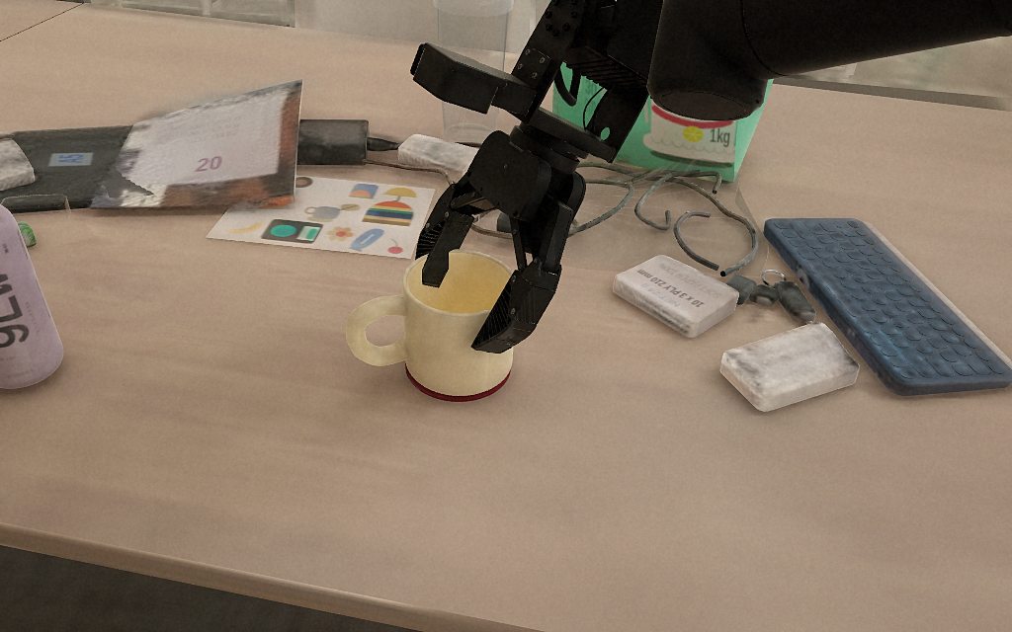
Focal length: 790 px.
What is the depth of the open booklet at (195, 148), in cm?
94.3
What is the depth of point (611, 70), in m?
0.564
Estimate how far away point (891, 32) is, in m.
0.388
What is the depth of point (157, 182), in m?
0.892
